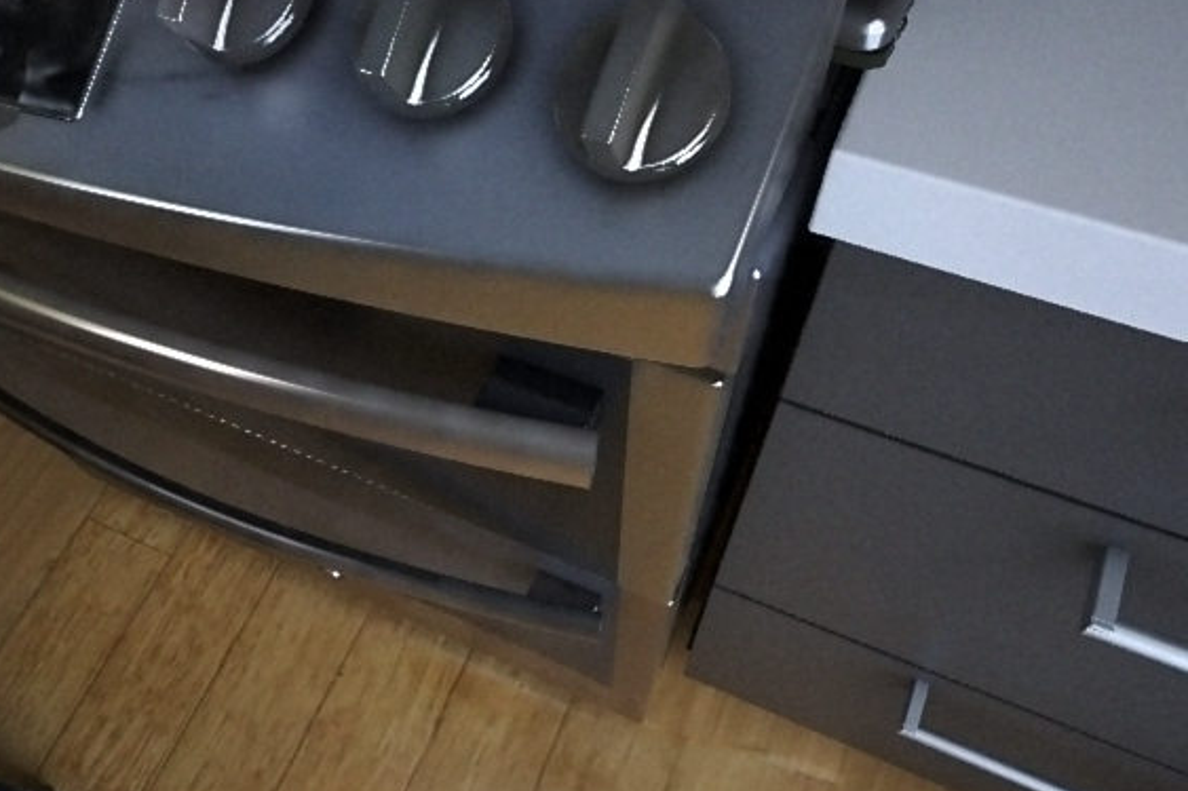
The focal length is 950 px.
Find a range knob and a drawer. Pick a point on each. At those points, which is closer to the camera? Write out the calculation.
Range knob: at (638, 102), depth ~ 26.1 cm
Drawer: at (813, 553), depth ~ 62.7 cm
Comparison: 26.1 < 62.7
Closer: range knob
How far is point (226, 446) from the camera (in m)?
0.80
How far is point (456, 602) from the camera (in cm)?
70.3
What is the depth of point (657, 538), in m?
0.53
